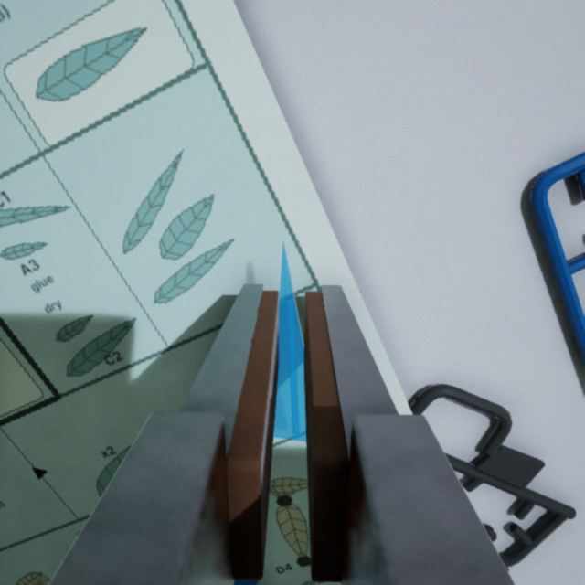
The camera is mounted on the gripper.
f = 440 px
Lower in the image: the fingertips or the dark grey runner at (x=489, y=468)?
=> The dark grey runner at (x=489, y=468).
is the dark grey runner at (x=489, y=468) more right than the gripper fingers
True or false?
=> True.
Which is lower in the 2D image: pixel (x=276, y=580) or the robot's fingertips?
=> Pixel (x=276, y=580).
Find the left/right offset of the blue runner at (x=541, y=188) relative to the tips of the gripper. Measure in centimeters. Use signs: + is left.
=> -5.2
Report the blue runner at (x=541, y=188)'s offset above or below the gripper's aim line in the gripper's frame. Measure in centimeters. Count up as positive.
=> 2.4
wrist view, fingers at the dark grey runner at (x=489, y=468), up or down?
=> down
